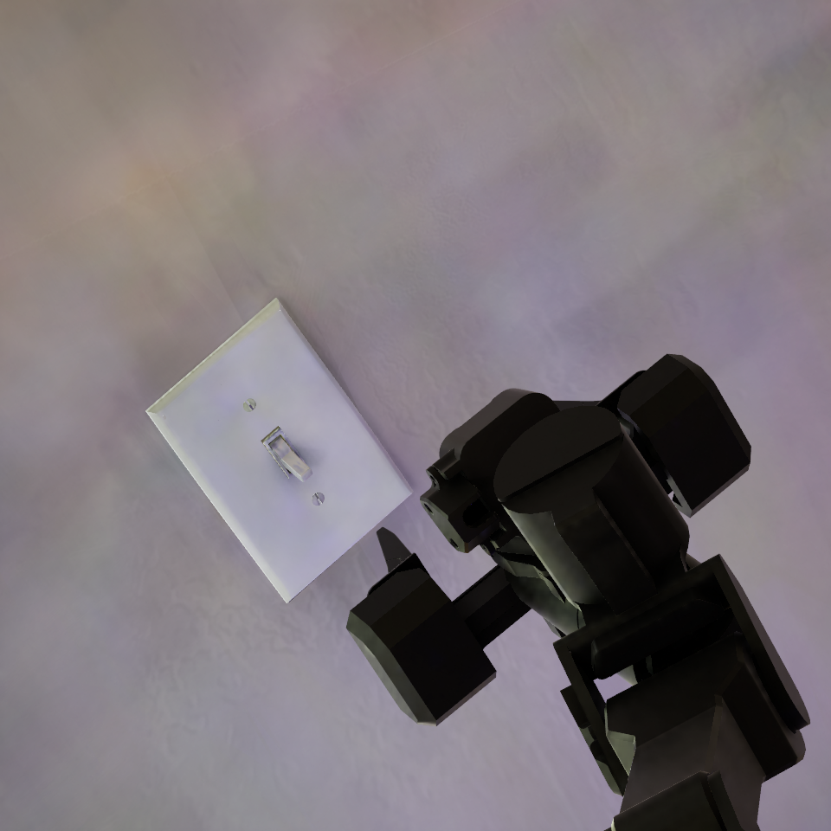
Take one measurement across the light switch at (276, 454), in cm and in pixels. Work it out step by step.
Actual size ~ 8.1 cm
Edge pixels: (211, 502), (350, 400)
Size in pixels = sqrt((350 - 211)**2 + (502 - 400)**2) = 172 px
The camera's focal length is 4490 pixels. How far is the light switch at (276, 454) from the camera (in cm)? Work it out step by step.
Depth = focal length * actual size / size in pixels = 4490 * 8.1 / 172 = 211.4 cm
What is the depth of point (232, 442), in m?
2.06
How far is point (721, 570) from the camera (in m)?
1.76
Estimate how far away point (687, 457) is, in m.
1.91
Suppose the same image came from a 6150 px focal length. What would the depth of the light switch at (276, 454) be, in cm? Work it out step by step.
Depth = focal length * actual size / size in pixels = 6150 * 8.1 / 172 = 289.6 cm
